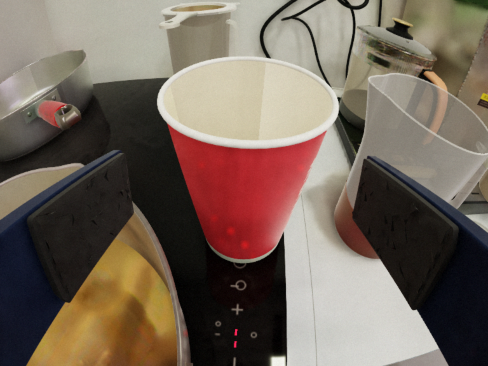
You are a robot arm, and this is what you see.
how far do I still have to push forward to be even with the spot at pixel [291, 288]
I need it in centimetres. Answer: 12.9
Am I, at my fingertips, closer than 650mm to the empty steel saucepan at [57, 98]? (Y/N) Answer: Y
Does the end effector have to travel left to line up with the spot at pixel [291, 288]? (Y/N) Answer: N
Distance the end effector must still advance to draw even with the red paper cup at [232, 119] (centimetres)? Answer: 9.7
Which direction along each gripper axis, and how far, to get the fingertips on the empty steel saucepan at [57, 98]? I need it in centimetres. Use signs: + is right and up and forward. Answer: (-25.1, 4.2, 20.0)
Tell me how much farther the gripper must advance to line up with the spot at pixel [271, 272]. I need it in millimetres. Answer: 66
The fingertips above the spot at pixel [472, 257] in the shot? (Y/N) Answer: Y
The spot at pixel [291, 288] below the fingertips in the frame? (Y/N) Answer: Y
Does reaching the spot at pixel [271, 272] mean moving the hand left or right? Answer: right
